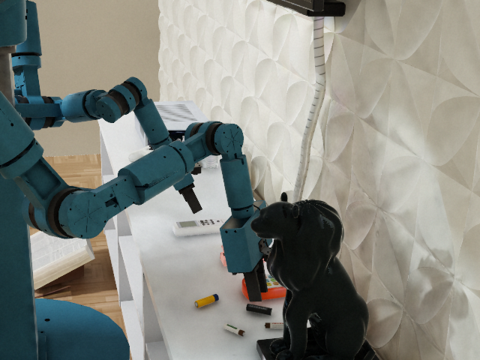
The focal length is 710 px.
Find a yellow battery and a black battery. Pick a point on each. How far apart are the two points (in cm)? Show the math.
Yellow battery: pixel (199, 301), depth ≈ 136.2 cm
Black battery: pixel (260, 308), depth ≈ 134.6 cm
Difference in the image plane ≈ 11.6 cm
Depth difference = 136.2 - 134.6 = 1.6 cm
Total distance = √(difference in the image plane² + depth difference²) = √(11.6² + 1.6²) = 11.7 cm
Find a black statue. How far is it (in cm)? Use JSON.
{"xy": [298, 234], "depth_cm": 107.3}
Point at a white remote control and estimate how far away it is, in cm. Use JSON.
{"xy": [205, 229], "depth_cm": 167.9}
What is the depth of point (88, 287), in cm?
252.9
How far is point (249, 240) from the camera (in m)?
1.254
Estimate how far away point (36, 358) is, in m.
1.563
